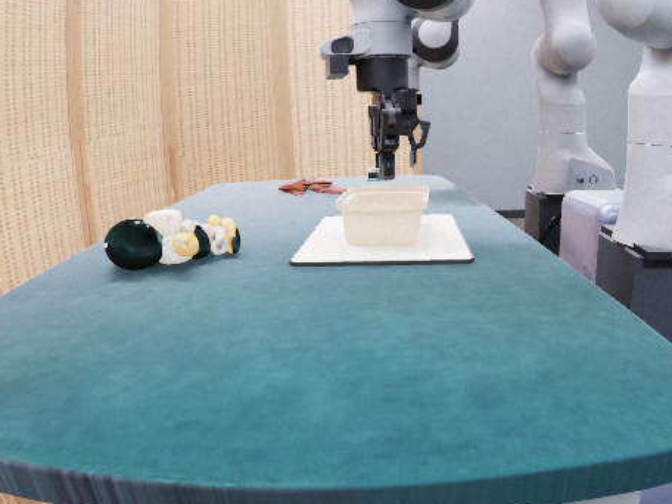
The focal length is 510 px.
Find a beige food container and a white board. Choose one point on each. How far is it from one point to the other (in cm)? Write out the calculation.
Beige food container: at (366, 212), depth ≈ 65.0 cm
White board: at (329, 252), depth ≈ 64.1 cm
Gap across the image ≈ 6.9 cm
Depth gap = 65.0 - 64.1 = 0.9 cm
Distance = √(gap across the image² + depth gap²) = √(6.9² + 0.9²) = 7.0 cm
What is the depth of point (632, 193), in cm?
64.3
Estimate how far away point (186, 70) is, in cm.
165.7
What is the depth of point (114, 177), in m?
1.357
